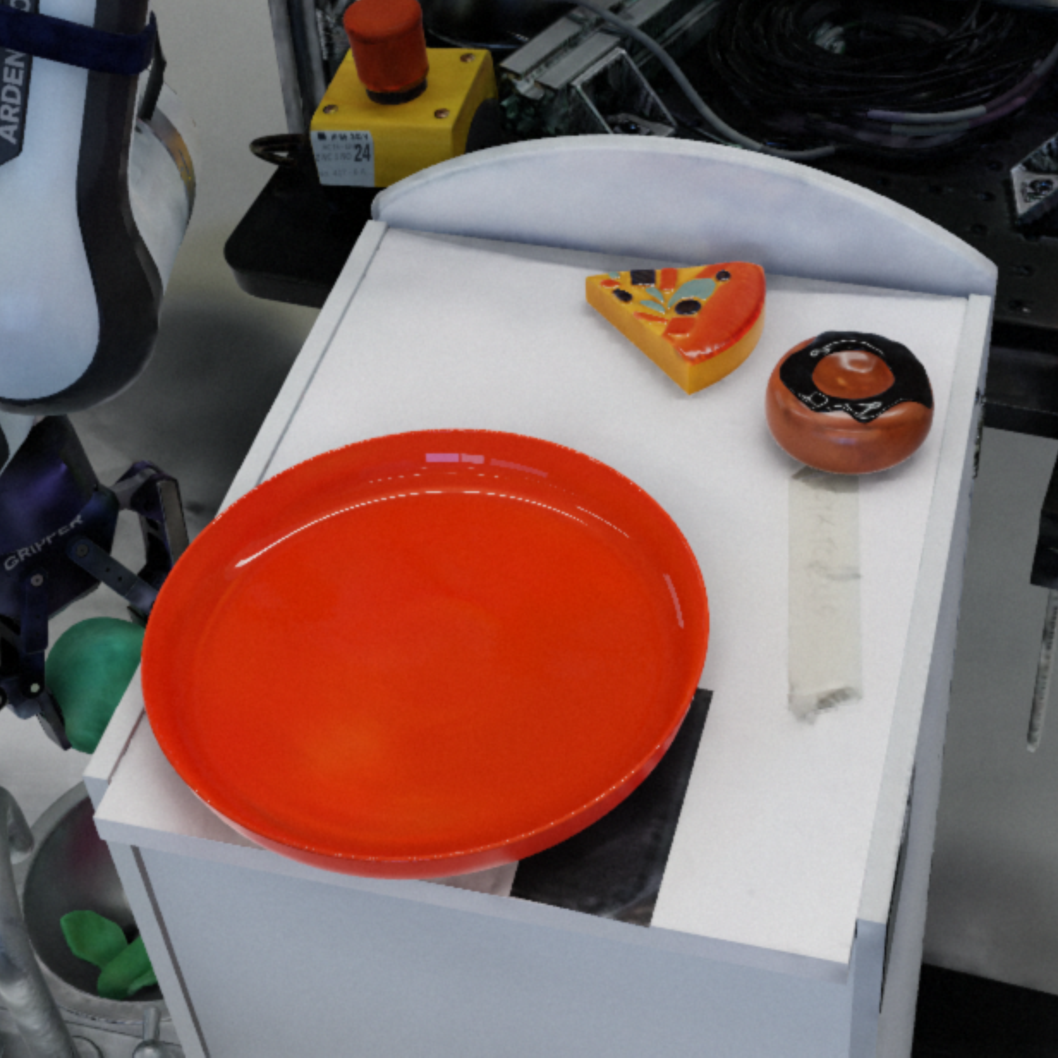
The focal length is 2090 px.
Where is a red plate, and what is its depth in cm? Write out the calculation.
Position in the image: (481, 610)
Opposite edges: (140, 653), (707, 653)
Span in pixels = 707 − 140 = 567 px
Real span ≈ 18.4 cm
Depth = focal length × real span / span in pixels = 2090 × 18.4 / 567 = 67.8 cm
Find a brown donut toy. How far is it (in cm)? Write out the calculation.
Position in the image: (821, 404)
Opposite edges: (764, 401), (933, 401)
Span in pixels = 933 − 764 = 169 px
Real span ≈ 6.0 cm
Depth = focal length × real span / span in pixels = 2090 × 6.0 / 169 = 74.2 cm
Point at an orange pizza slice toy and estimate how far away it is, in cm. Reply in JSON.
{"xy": [689, 339], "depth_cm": 77.5}
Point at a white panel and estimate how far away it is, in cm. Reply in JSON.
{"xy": [517, 189], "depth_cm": 83.3}
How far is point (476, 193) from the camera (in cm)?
83.9
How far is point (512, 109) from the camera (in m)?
1.063
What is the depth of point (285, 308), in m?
2.093
